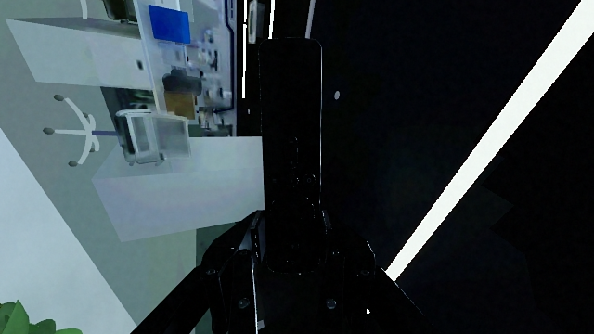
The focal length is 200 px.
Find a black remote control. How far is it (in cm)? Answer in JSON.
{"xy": [289, 60], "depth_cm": 11.1}
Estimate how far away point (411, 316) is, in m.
0.07
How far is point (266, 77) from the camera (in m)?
0.11
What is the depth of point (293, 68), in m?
0.11
